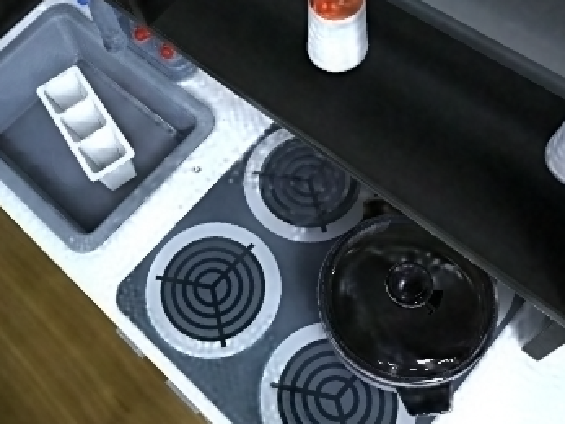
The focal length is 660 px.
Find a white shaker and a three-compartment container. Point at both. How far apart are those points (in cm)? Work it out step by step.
White shaker: at (332, 13), depth ≈ 34.3 cm
Three-compartment container: at (75, 111), depth ≈ 69.0 cm
Offset across the image ≈ 20.6 cm
Depth offset = 69.0 - 34.3 = 34.7 cm
Distance = sqrt(offset across the image^2 + depth offset^2) = sqrt(20.6^2 + 34.7^2) = 40.4 cm
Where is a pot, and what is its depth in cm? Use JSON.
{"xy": [414, 395], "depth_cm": 44.2}
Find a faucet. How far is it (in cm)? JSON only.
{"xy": [111, 33], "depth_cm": 54.1}
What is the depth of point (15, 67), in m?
0.72
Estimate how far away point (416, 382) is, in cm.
43.7
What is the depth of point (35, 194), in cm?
62.7
